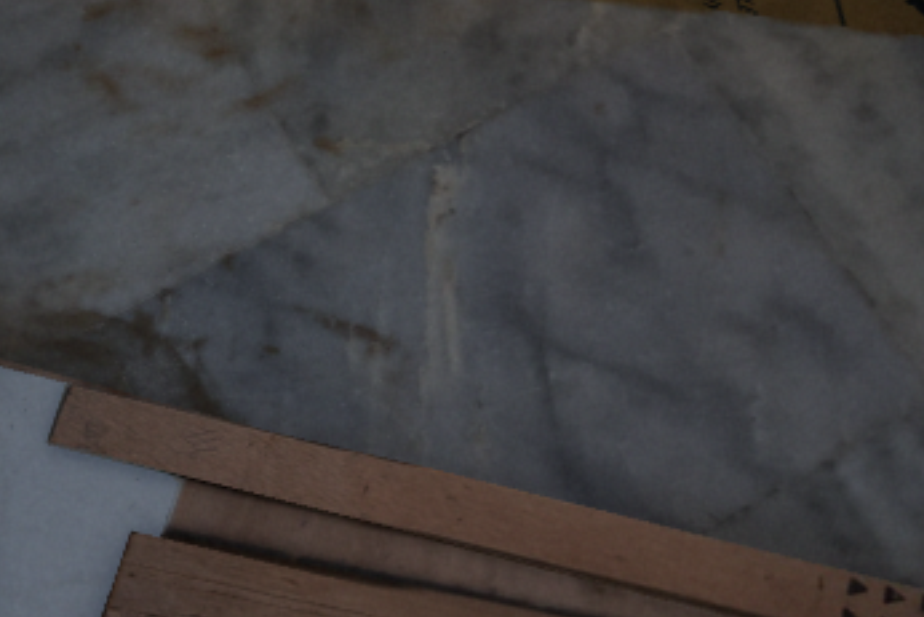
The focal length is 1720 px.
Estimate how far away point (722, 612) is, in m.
1.126
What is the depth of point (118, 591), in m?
1.129
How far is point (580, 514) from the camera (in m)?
1.154
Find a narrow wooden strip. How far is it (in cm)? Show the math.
Pixel: (137, 442)
Edges: (594, 582), (611, 513)
Span in the image = sqrt((611 - 594)**2 + (582 - 513)**2) = 71 px
True span ~ 4.9 cm
Depth = focal length * true span / span in the image = 1720 * 4.9 / 71 = 118.7 cm
